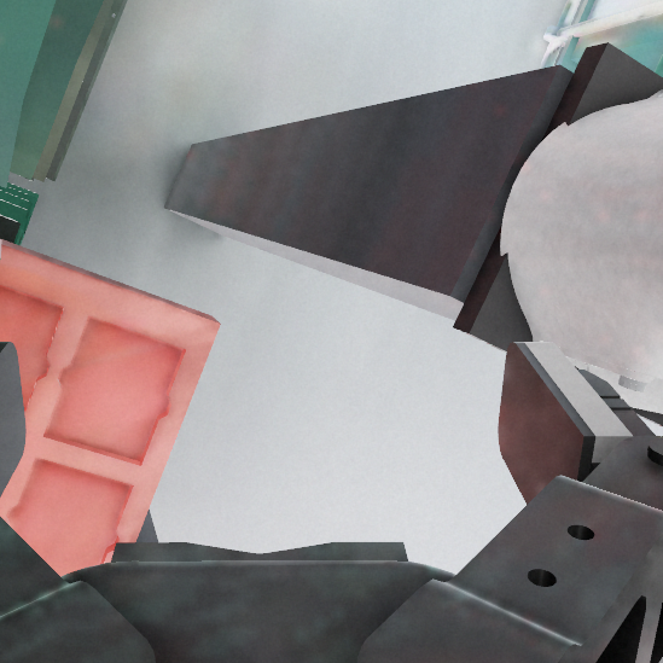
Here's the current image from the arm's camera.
### Which way to the point at x=638, y=263 from the tool tip, left or right?
Right

### Which way to the point at x=585, y=295 from the tool tip, left or right?
Right

### Which way to the point at x=493, y=337 from the tool tip, left or right?
Right

### Can you tell how far the point at x=585, y=295 is from the camera, in inches?
16.2 inches

### would 5 inches of forward travel leave the gripper short of the point at x=493, y=337
Yes or no?
Yes

